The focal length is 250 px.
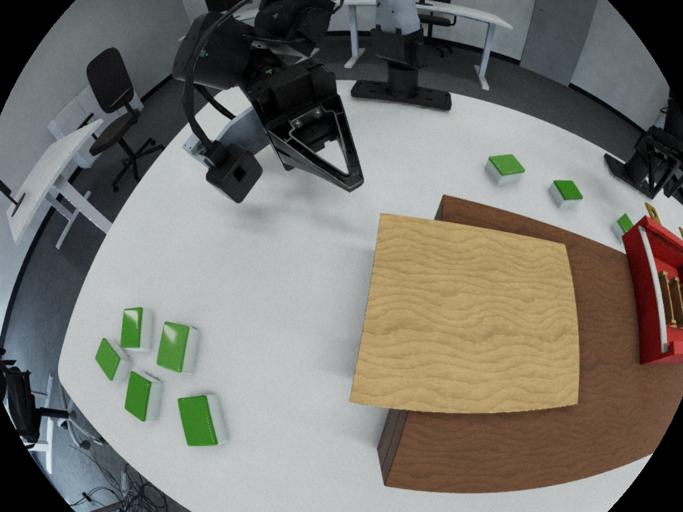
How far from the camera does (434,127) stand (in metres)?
0.38

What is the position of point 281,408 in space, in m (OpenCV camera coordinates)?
(-0.058, 0.147, 0.211)

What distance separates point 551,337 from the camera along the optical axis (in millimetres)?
129

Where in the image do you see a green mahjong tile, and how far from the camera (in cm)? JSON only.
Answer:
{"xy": [567, 196], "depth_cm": 26.7}

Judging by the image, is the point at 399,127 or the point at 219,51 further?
the point at 399,127

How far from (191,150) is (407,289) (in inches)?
7.98

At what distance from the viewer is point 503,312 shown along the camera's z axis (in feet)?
0.47

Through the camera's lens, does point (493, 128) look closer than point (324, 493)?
No

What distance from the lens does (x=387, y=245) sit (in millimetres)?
173

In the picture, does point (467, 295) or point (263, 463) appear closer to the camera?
point (467, 295)

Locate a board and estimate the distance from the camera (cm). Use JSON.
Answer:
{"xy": [441, 325], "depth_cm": 14.5}

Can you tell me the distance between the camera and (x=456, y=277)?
0.16 meters

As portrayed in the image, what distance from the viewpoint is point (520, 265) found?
157 millimetres

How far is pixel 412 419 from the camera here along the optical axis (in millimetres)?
125

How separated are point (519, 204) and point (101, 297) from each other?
2.186 ft

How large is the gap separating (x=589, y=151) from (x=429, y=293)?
2.048 ft

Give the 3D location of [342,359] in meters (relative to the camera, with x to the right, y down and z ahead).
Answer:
(0.001, 0.099, 0.230)

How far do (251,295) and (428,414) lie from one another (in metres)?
0.21

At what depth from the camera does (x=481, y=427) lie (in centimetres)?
11.6
